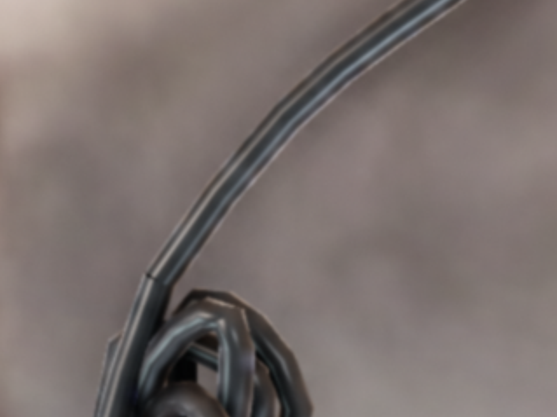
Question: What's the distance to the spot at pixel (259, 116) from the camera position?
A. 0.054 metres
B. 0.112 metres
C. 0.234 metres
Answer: B

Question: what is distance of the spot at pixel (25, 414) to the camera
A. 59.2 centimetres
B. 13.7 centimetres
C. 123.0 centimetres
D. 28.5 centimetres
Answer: B

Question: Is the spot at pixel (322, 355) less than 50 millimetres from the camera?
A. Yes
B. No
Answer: B

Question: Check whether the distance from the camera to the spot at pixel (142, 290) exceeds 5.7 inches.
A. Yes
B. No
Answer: B

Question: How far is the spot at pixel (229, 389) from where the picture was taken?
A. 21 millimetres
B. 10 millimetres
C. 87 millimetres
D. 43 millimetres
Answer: C

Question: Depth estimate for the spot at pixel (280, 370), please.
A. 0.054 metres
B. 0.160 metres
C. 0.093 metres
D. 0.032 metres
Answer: C

